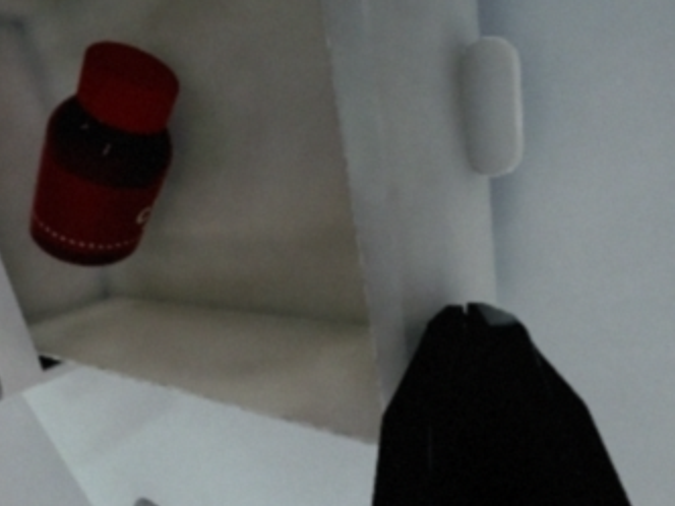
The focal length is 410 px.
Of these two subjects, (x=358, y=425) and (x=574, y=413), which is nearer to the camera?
(x=574, y=413)

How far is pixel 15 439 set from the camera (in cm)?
48.9

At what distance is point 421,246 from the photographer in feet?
0.298

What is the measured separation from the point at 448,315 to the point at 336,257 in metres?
0.087

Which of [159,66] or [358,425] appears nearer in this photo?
[358,425]

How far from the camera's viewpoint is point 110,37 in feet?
0.725

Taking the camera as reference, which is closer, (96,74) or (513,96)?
(513,96)

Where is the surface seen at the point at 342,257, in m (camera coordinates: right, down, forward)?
(0.007, 0.002, 0.170)

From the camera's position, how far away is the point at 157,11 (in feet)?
0.644

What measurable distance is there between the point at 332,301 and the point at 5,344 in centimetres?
13.7

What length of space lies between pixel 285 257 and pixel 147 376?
6.6cm

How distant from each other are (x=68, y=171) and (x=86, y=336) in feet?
0.268

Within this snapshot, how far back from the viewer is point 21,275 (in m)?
0.265

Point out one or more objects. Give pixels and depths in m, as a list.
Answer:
- small red bottle (100, 216): 0.206 m

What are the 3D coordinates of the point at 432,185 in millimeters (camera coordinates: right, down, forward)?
(24, -16, 94)

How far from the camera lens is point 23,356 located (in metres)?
0.215

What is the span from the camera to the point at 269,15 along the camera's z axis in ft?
0.526

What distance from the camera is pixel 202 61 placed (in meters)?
0.189
